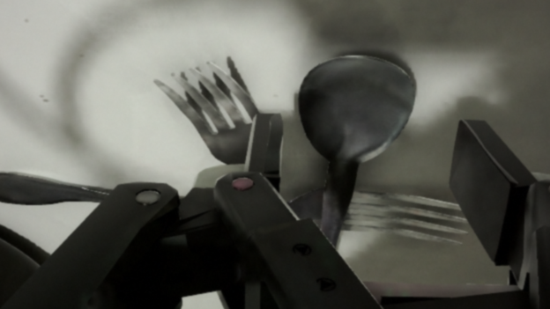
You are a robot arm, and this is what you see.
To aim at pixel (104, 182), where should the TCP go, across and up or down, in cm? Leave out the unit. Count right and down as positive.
-9.3, +4.5
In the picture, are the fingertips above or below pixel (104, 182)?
above
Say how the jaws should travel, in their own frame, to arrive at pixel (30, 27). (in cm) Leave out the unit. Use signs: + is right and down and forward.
-10.2, -2.4, +3.6
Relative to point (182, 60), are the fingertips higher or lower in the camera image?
lower
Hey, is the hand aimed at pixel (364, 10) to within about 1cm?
no
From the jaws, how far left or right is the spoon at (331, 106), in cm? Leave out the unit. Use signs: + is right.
-0.5
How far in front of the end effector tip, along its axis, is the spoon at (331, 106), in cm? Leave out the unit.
4.2
